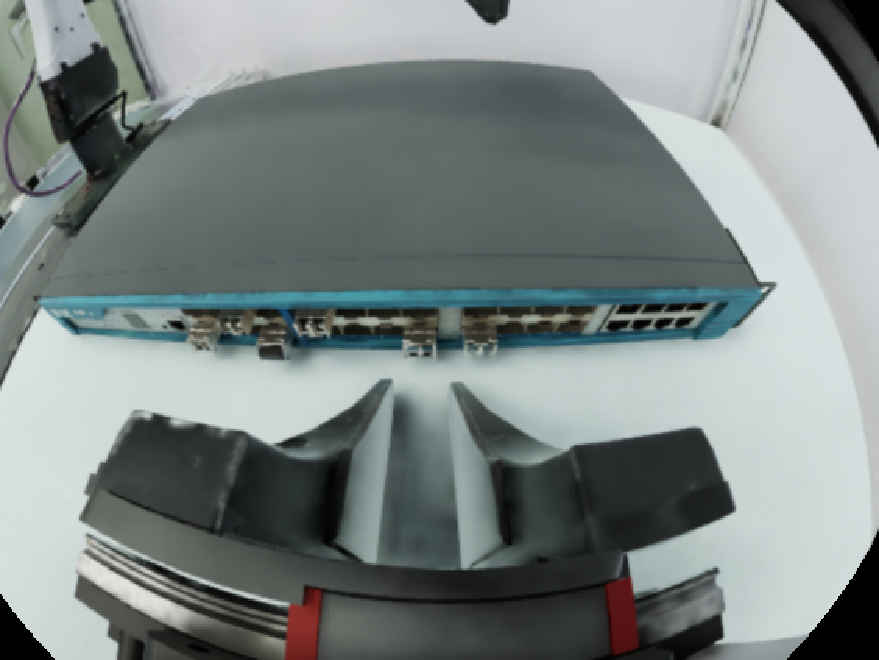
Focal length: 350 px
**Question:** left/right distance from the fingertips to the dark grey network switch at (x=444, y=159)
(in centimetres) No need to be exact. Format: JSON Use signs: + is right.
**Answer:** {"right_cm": 1}

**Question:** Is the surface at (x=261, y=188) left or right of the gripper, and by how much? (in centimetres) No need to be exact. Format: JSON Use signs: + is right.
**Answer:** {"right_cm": -9}

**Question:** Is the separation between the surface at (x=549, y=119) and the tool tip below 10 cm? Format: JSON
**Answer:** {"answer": false}

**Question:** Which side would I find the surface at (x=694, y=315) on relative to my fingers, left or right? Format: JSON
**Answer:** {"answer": "right"}

